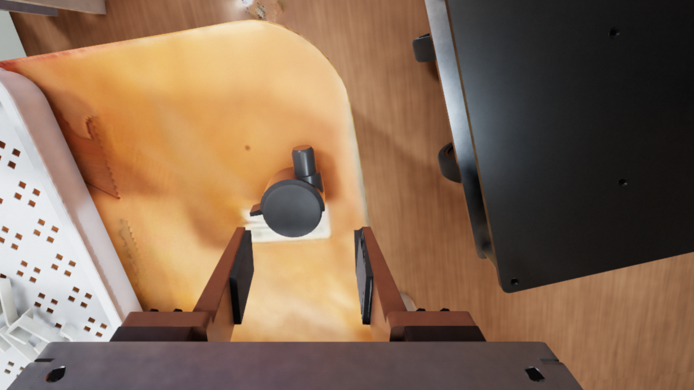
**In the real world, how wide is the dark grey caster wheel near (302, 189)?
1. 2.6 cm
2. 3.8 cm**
2. 3.8 cm

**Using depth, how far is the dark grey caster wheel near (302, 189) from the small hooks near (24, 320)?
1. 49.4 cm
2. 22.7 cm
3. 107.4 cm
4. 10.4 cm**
2. 22.7 cm

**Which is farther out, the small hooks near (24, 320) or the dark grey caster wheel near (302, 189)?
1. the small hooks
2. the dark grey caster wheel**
1. the small hooks

